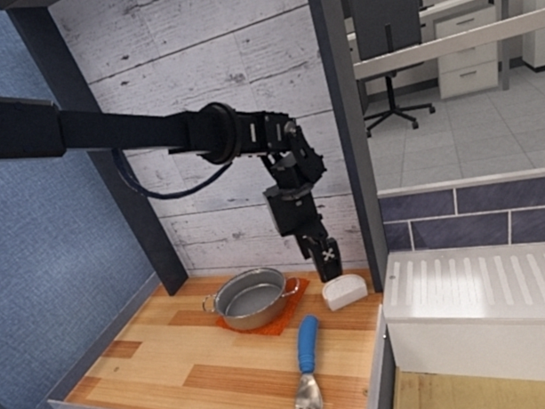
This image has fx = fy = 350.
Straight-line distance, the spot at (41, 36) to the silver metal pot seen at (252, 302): 17 inches.
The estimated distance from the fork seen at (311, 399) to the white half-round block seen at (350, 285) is 6 inches.
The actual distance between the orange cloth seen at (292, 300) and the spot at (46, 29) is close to 19 inches.
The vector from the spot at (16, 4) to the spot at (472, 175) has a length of 75 inches.
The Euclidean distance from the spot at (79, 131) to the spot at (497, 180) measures 17 inches.
